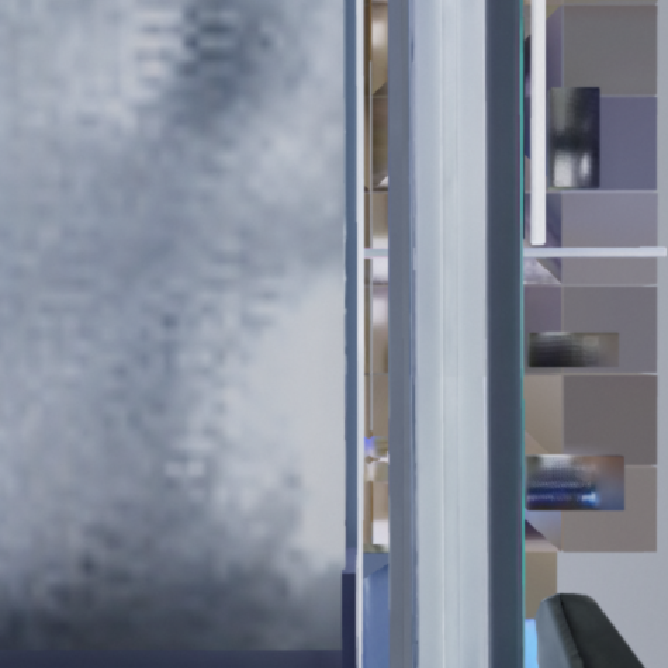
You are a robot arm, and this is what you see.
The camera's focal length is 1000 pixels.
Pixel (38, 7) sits 6.8 centimetres from the camera.
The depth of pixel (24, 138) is 6.9 centimetres.
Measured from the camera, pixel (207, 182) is 6.8 centimetres away.
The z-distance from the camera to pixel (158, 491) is 7.0 centimetres.
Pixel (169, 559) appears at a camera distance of 7.0 centimetres.
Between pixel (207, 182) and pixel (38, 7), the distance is 1.6 centimetres.
